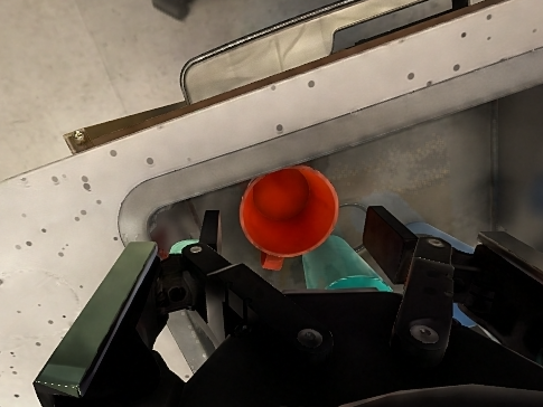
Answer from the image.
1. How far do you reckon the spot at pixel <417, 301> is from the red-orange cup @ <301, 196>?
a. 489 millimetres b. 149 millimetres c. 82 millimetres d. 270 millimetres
b. 149 millimetres
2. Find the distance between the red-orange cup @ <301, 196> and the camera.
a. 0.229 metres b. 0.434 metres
a. 0.229 metres
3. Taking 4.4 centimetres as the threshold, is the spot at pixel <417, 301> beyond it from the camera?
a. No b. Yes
b. Yes
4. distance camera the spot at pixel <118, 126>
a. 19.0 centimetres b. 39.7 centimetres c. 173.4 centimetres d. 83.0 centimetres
a. 19.0 centimetres
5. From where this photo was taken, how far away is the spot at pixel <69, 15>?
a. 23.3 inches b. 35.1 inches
a. 23.3 inches
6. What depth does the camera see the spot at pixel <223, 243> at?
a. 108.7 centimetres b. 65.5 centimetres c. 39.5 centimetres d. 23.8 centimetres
d. 23.8 centimetres
